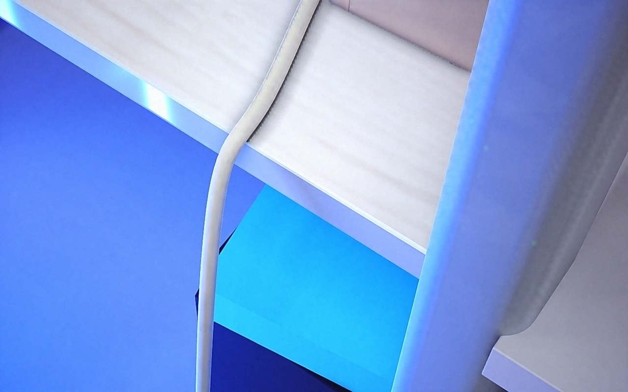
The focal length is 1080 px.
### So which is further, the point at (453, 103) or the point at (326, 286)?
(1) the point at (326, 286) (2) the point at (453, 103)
1

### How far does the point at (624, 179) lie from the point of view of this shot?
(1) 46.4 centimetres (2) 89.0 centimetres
1

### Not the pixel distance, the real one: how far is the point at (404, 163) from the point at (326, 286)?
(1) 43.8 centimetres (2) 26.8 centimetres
2

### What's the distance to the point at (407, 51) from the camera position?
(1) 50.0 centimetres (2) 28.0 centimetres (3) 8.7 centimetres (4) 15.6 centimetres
1

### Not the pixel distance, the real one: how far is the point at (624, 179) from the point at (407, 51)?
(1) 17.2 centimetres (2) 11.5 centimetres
2

